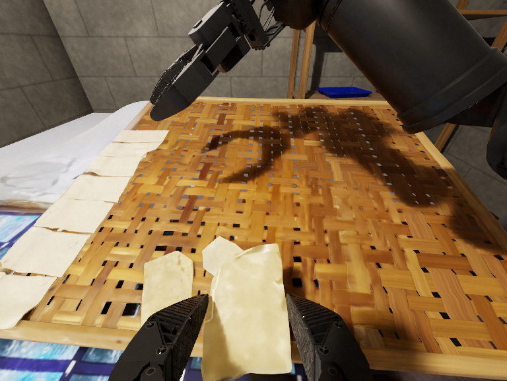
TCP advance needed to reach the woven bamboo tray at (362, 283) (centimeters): 9
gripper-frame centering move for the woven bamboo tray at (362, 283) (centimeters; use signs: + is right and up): (+15, -3)
